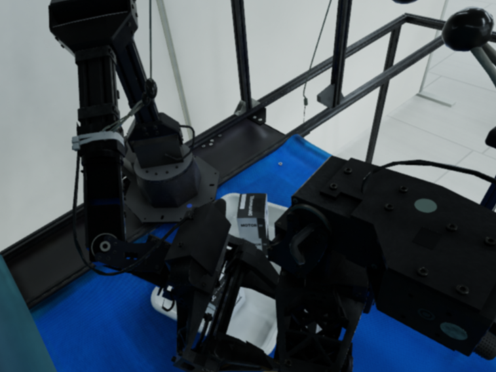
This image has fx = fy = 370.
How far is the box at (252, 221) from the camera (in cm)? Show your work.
True size ≈ 8.0 cm
Edge pixels: (252, 193), (252, 238)
Size in pixels = 238 - 193 = 45 px
Distance = focal length × true size / size in pixels = 370 × 8.0 / 45 = 65.8 cm
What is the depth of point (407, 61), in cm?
100.8
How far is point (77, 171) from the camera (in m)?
0.41
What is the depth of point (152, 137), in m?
0.70
